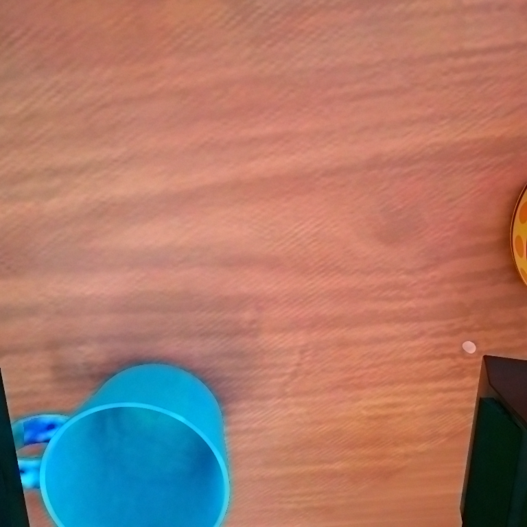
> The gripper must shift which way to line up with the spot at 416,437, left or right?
For the spot at 416,437, it's right.
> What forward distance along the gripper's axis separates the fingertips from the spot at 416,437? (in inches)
Approximately 4.9 inches.
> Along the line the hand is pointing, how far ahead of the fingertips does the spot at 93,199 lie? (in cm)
Around 13.2 centimeters to go.
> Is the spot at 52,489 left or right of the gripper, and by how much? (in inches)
About 2.4 inches to the left.
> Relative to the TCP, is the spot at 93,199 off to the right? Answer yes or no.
no
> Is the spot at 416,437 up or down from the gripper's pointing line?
Shift down.
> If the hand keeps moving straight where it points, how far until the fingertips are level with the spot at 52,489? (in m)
Still 0.088 meters.
